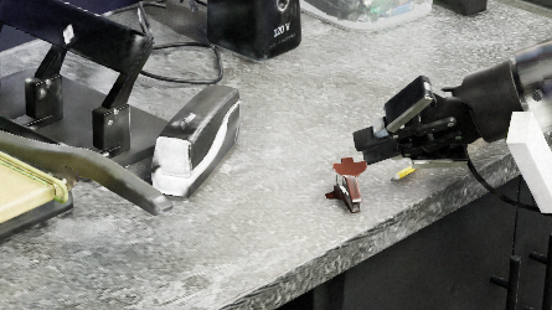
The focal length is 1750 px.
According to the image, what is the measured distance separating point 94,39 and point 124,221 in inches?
9.38

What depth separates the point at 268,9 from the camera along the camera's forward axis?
84.24 inches

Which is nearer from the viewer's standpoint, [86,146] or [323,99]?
[86,146]

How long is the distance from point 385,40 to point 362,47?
0.129ft

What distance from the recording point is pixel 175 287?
167.3 centimetres

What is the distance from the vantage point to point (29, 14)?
198.1 centimetres

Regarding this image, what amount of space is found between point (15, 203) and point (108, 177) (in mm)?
95

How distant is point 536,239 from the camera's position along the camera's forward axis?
6.870 ft

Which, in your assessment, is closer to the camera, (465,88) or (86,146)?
(465,88)

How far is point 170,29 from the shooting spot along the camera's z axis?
2.258 metres

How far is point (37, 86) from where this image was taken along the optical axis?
1.923 meters

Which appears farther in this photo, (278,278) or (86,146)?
(86,146)

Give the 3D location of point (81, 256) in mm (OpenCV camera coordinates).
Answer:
(-193, 100, 1722)

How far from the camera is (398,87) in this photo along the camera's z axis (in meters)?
2.108

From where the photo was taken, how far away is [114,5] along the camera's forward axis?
7.579ft

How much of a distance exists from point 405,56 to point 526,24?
20.2 centimetres

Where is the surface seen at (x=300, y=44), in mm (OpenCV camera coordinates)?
(31, -141, 2223)

